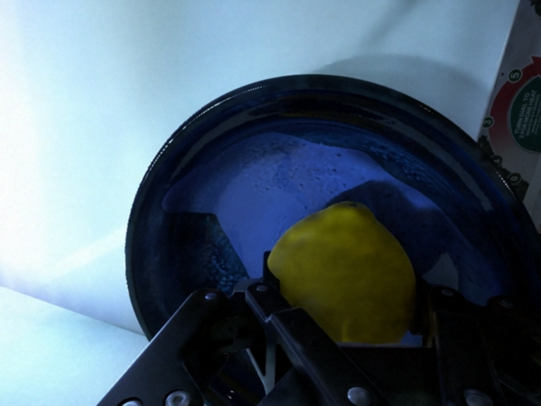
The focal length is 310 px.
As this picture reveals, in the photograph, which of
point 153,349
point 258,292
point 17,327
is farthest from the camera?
point 17,327

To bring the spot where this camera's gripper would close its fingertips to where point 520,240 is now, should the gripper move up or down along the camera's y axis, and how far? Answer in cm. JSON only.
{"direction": "up", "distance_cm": 2.0}

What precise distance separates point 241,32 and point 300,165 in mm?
84

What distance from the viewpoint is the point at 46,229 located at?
0.895 ft

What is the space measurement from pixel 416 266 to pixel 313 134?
91 mm

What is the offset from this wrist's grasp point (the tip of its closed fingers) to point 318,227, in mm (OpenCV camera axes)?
(-12, -24, -39)

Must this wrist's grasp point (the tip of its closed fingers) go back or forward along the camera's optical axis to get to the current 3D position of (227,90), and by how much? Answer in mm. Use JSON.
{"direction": "forward", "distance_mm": 21}

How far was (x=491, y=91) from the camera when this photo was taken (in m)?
0.151

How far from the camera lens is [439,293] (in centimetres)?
11.6

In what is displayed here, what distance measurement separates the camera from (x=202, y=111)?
0.123m

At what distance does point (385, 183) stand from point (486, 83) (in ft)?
0.217

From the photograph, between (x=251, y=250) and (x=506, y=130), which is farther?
(x=506, y=130)

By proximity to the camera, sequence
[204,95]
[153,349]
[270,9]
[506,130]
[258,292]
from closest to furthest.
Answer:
[153,349] → [258,292] → [270,9] → [204,95] → [506,130]

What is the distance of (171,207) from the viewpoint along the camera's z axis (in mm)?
161

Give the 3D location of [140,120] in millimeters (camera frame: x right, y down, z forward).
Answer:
(-89, -56, 215)

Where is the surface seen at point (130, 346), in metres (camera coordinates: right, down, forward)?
(-0.115, 0.118, 0.259)

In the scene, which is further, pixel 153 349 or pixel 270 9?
pixel 270 9

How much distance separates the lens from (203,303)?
0.352 ft

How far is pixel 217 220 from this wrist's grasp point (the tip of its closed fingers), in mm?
71

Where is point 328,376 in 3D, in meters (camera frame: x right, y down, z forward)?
(0.013, 0.039, 0.071)

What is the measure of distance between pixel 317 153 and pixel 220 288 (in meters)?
0.107

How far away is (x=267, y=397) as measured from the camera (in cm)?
7.5

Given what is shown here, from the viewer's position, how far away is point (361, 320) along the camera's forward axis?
11.6 centimetres

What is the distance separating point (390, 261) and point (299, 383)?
0.207 ft

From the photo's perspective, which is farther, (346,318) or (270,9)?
(270,9)

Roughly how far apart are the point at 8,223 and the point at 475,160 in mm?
357

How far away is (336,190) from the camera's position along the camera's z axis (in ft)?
0.562
